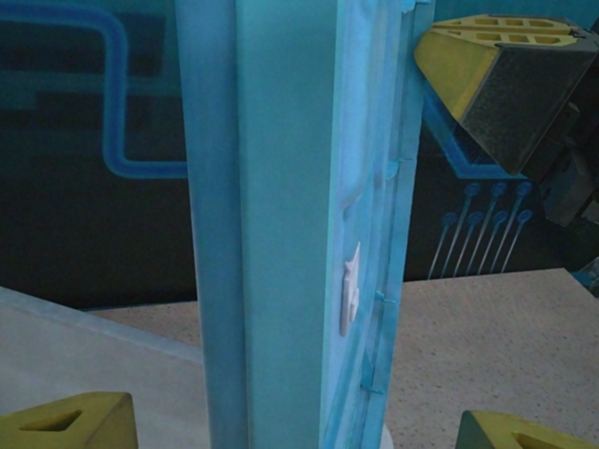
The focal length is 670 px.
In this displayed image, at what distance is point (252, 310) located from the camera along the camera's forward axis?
0.075 metres

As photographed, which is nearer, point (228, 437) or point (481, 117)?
point (228, 437)

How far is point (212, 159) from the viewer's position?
6.9 centimetres

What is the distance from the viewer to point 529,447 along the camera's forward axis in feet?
0.263

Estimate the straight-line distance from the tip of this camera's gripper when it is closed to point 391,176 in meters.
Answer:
0.224

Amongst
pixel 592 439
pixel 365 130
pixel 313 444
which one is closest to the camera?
pixel 313 444

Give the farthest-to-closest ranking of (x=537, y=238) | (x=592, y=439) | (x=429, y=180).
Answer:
(x=537, y=238) → (x=429, y=180) → (x=592, y=439)

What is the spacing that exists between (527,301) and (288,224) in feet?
2.635

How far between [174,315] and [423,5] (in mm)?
465

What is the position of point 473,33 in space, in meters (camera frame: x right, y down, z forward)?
(0.074, -0.081, 0.283)

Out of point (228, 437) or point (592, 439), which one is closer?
point (228, 437)

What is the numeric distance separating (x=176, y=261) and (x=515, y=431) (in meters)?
0.615

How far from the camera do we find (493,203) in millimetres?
786

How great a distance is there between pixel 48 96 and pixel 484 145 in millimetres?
388

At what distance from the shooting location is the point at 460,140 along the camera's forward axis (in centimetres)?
71.6

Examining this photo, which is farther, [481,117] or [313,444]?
[481,117]

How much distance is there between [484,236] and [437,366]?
202mm

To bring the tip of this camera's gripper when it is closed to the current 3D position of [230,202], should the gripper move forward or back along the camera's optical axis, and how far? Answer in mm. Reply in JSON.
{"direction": "back", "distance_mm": 23}

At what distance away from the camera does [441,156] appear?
0.719m

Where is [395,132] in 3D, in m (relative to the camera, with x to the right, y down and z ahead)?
(0.046, -0.044, 0.319)

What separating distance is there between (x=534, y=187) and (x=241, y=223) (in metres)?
0.781

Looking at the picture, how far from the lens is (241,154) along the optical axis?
0.214 ft

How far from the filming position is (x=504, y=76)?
269 millimetres

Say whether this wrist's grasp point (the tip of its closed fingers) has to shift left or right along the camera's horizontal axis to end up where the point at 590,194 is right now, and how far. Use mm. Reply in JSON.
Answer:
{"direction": "right", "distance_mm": 120}

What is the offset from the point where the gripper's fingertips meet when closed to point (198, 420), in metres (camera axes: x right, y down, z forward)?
(-0.061, 0.090, 0.313)

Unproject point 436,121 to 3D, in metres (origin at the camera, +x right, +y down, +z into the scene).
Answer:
(0.142, -0.106, 0.691)

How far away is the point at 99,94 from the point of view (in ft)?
1.821
